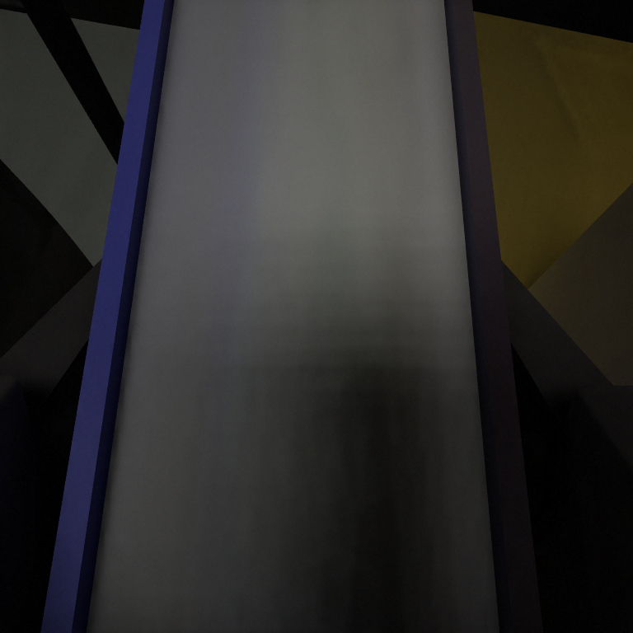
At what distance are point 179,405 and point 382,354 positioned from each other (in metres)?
0.017

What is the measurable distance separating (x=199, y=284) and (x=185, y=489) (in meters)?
0.017

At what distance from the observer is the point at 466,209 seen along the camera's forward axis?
48mm

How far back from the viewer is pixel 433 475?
1.63 inches

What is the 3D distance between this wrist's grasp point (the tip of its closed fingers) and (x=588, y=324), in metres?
0.157

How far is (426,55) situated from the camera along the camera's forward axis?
0.182ft

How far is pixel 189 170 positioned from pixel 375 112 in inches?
0.74

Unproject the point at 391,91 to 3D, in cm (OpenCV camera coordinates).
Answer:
(0.8, -2.2, 5.4)

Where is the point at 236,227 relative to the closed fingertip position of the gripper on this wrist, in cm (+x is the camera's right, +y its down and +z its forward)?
(-0.6, 0.0, -3.4)

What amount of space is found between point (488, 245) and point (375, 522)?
2.4 centimetres

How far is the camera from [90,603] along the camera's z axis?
0.126ft

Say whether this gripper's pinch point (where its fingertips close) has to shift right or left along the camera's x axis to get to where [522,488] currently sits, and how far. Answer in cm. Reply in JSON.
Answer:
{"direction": "right", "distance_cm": 1.6}

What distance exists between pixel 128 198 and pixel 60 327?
0.015m

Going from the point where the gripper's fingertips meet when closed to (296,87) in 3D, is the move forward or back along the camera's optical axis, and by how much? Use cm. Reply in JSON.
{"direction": "back", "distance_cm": 2.8}

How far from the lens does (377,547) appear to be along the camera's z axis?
0.130ft

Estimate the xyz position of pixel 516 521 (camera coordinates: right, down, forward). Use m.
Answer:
(0.014, 0.014, 0.038)

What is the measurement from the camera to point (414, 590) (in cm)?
3.9

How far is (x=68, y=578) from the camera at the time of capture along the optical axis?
37mm

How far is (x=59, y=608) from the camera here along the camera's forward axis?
0.118 feet

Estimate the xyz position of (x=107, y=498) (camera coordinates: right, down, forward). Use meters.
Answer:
(-0.016, 0.014, 0.041)

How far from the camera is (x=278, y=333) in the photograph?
4.5cm

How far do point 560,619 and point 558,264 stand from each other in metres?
0.264
